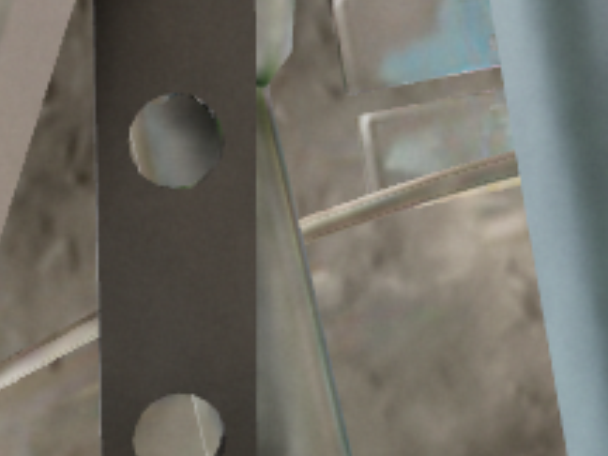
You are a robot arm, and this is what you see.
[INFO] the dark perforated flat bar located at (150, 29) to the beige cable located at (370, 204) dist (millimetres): 589
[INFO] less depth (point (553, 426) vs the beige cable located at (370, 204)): beige cable located at (370, 204)
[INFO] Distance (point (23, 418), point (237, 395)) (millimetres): 783
